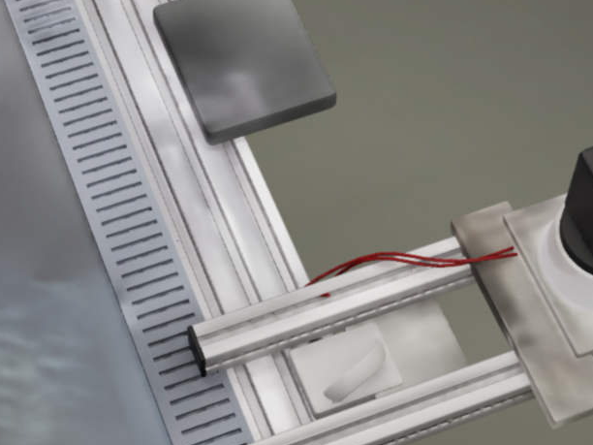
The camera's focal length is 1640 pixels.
the spot at pixel (153,388) camera depth (m): 1.19
Euclidean distance the spot at pixel (153,388) to the spot at pixel (52,3) (m): 0.36
viewer distance to the spot at pixel (119,159) (m): 1.29
range to the spot at pixel (215,100) (m): 1.30
the spot at pixel (119,159)–the spot at pixel (296,333) distance (m): 0.21
the spot at pixel (215,100) distance from the spot at pixel (461,278) (m): 0.24
the spot at pixel (242,47) range from camera (m): 1.33
